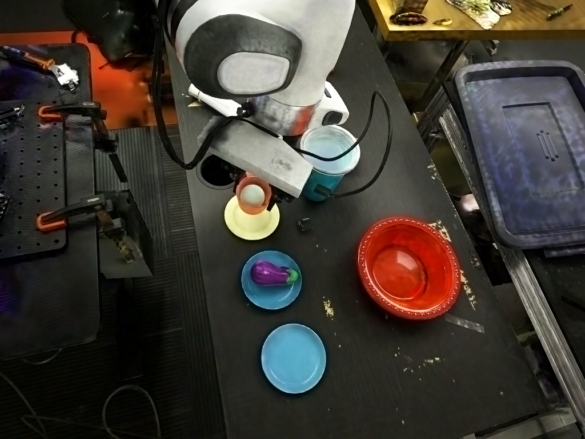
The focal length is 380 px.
The red bowl at (416,264) and the blue saucer at (281,366): which is further from the camera?
Options: the red bowl | the blue saucer
Answer: the red bowl
Please tell me the depth of the purple toy eggplant at (281,275) as seen from the camera.
Options: 15 inches | 37 inches | 23 inches | 58 inches
Answer: 23 inches
Depth-wise, which is further back, the bar clamp at (91,107) or point (570,18)?
Options: the bar clamp at (91,107) | point (570,18)
Answer: point (570,18)
How far away from the viewer does point (67,4) sit?
Options: 70 inches | 133 inches
Answer: 70 inches
What is the depth value of point (321,149)?
Options: 16 inches | 27 inches
Answer: 27 inches
What's the as-the-crow-flies distance from the red bowl at (416,264) to the blue saucer at (281,366)?
Options: 32 inches | 19 inches | 12 inches | 7 inches
Answer: 12 inches
